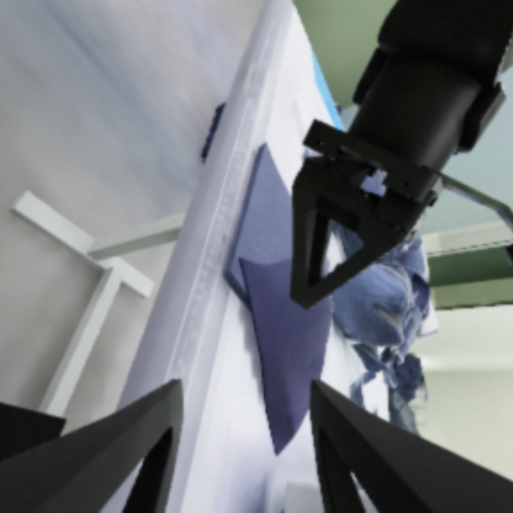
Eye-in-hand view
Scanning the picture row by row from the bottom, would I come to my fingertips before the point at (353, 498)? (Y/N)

N

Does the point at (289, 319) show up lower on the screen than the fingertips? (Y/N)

N

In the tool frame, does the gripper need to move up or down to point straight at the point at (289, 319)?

down

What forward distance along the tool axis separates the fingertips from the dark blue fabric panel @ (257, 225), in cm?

18.0 cm

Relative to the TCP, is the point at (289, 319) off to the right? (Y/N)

Y

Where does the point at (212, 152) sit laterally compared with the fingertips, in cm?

left by 3.5 cm

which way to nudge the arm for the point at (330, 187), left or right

right

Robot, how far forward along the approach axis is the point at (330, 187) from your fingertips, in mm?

88 mm

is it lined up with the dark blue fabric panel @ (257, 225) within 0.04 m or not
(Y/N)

Y

